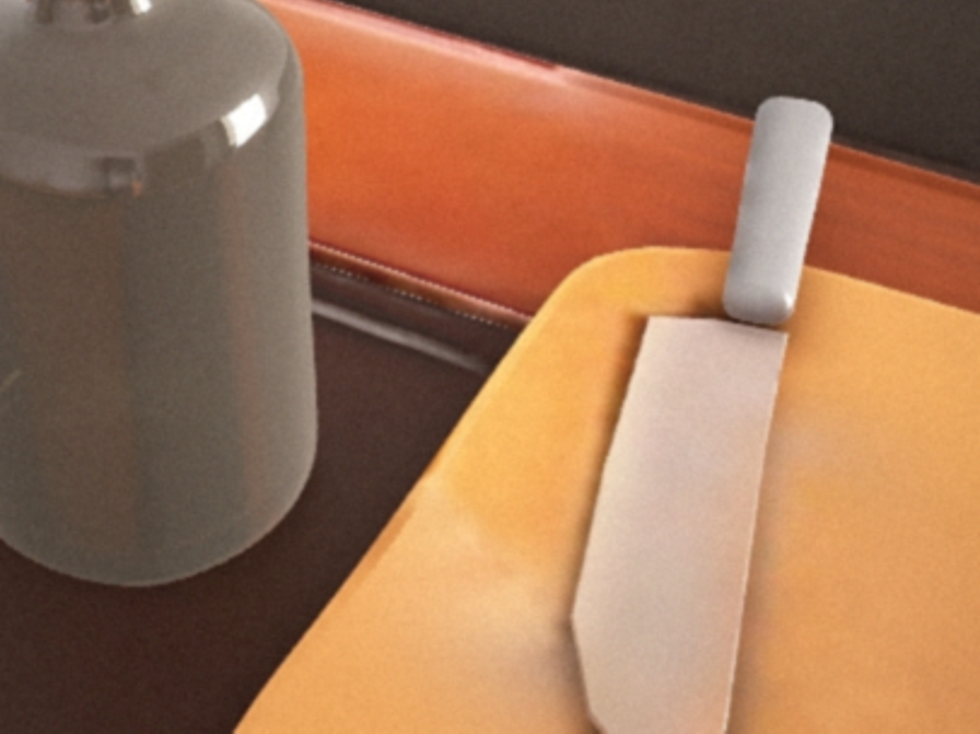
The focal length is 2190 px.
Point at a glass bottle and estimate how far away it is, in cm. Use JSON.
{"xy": [95, 387], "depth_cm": 49.9}
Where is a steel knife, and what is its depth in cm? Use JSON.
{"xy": [665, 571], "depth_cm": 50.6}
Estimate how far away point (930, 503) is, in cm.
53.2
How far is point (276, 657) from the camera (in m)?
0.521
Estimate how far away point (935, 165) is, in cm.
189.2
